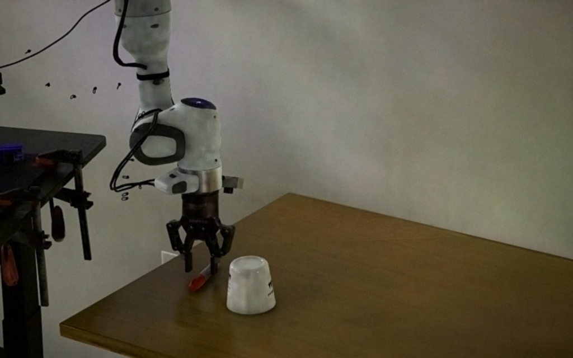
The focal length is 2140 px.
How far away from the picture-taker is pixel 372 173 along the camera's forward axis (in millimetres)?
4556

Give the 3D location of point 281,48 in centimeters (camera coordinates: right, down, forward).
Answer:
(-1.1, -28.0, 458.8)

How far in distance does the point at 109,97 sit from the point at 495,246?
41.63 inches

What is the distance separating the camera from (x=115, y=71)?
4.904 m

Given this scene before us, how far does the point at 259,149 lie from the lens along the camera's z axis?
4722 millimetres

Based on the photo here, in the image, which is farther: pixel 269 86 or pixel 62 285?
pixel 62 285

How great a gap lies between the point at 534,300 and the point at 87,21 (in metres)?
1.346

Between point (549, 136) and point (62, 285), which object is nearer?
point (549, 136)

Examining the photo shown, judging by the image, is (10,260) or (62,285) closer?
(10,260)

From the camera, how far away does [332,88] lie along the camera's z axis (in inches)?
178.83

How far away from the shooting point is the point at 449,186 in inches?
175.03

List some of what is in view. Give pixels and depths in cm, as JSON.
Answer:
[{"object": "white cup", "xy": [249, 282], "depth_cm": 412.2}]

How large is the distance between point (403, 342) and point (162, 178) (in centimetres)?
59.8

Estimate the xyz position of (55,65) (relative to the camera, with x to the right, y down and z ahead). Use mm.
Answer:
(-541, -266, 5012)

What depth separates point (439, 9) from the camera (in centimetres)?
430.8

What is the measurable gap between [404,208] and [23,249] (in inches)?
31.90

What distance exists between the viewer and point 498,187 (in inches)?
172.10

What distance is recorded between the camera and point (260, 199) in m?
4.772
